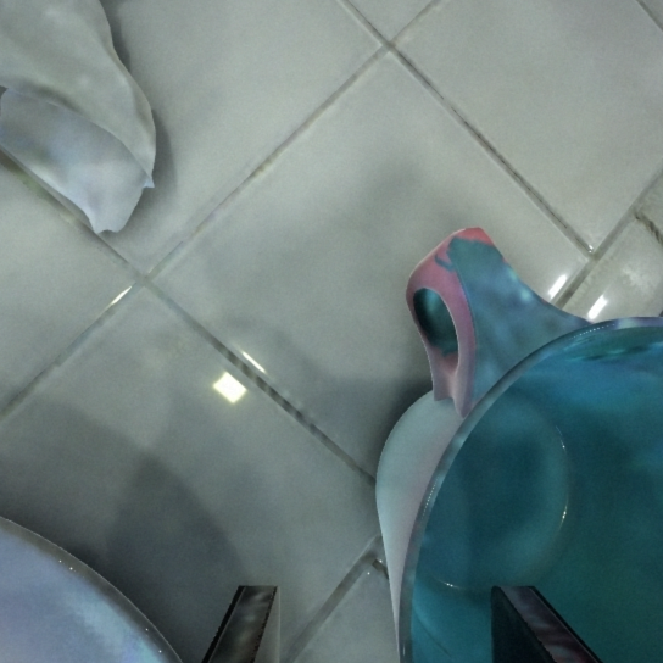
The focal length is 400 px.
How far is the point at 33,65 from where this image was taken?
0.256 ft

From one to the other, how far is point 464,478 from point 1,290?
144 millimetres

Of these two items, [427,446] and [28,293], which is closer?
[427,446]

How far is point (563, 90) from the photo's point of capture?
0.15 meters

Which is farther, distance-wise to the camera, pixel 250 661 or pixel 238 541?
pixel 238 541

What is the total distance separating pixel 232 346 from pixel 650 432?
0.387 ft

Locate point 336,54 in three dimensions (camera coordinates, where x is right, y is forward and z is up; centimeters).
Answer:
(0.2, 13.1, 9.1)

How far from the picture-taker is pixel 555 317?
68mm

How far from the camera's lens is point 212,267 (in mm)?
121

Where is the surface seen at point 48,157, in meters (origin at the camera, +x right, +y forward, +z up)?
(-0.078, 0.112, 0.048)

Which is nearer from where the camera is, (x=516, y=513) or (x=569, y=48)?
(x=516, y=513)

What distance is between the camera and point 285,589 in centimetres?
11.9

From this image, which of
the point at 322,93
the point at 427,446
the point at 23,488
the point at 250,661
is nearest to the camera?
the point at 250,661

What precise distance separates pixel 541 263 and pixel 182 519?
143mm

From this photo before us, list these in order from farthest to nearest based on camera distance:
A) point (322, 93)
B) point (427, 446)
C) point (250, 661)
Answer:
point (322, 93), point (427, 446), point (250, 661)

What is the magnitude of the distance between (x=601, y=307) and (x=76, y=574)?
17.3cm

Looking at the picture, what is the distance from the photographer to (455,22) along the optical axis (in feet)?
0.46

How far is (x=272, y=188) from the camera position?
125 mm

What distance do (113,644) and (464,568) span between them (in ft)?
0.31

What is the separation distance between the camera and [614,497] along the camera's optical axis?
119 mm

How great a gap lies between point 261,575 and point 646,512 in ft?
0.37

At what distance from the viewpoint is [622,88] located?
0.494 feet

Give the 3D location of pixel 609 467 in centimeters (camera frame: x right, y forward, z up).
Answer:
(8.5, 12.0, -4.1)
